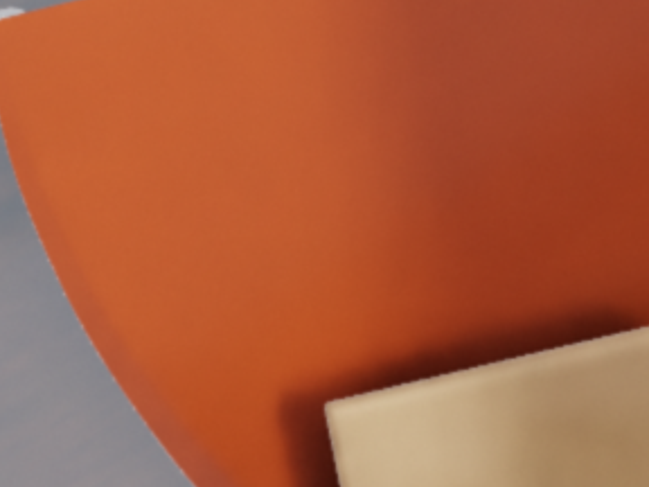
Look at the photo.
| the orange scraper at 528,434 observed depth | 9.8 centimetres. |
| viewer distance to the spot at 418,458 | 9.9 centimetres. |
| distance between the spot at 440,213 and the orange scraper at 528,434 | 2.7 centimetres. |
